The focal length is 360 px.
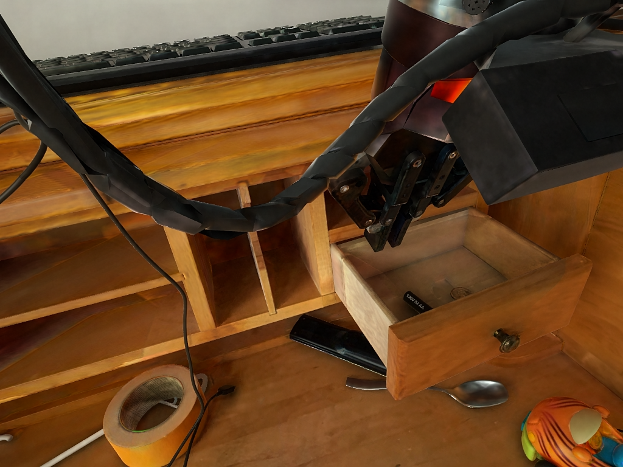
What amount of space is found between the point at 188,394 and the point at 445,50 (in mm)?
486

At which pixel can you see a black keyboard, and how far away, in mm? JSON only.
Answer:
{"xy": [272, 47], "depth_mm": 267}

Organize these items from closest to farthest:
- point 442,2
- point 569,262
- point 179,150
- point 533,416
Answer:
point 442,2 < point 179,150 < point 569,262 < point 533,416

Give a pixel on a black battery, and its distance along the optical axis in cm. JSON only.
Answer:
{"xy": [412, 299], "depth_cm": 38.0}

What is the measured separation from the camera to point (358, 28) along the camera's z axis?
0.951ft

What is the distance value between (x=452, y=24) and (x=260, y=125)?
188 millimetres

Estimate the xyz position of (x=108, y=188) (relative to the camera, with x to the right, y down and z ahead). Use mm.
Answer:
(-43, -9, 75)

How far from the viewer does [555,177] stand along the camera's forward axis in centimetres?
10.5

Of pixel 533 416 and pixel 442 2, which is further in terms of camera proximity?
pixel 533 416

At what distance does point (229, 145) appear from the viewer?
0.922ft

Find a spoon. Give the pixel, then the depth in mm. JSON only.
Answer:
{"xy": [480, 388], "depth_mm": 470}

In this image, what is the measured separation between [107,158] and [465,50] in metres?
0.103

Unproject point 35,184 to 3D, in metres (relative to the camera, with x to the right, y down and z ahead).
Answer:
(-0.196, -0.035, 0.253)

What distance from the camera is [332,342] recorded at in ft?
1.788

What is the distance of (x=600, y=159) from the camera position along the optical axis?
103mm

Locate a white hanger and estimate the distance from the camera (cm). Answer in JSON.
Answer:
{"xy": [56, 460], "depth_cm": 45.4}

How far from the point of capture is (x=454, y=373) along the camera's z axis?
329 mm

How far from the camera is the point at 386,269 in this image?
17.52 inches

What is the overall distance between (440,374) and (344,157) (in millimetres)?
280

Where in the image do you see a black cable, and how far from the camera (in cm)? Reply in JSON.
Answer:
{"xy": [225, 390], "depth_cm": 49.8}

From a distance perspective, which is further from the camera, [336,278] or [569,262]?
[336,278]

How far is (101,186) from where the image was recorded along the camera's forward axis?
7.5 cm
